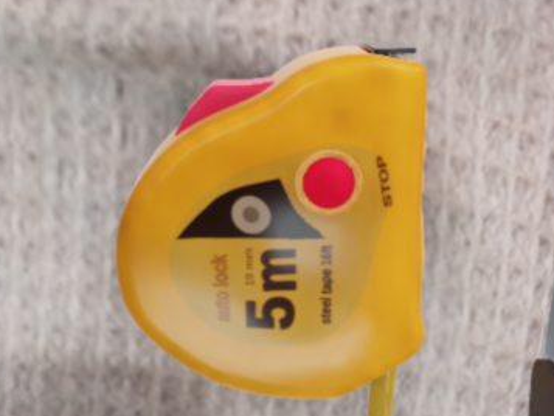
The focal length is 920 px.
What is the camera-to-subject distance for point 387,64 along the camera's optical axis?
0.183 meters

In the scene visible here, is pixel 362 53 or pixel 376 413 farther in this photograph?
pixel 376 413

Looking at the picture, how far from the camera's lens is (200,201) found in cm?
18.7

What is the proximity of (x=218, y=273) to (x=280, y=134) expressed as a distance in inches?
1.26

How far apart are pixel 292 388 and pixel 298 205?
41 mm

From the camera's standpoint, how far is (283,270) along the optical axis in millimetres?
192

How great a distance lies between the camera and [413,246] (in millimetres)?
191

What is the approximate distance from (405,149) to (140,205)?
5.5 cm

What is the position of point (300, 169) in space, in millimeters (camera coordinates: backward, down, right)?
(-184, -8, 5)

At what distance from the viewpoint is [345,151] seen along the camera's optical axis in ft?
0.605

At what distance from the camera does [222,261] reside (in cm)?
19.0

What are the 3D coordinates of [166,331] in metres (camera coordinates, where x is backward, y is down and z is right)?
(-0.194, 0.026, -0.023)

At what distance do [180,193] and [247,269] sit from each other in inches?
0.83

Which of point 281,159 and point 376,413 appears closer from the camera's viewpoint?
point 281,159

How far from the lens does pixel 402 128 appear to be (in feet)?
0.605

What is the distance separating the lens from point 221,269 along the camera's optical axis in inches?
7.50

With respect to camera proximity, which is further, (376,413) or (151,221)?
(376,413)
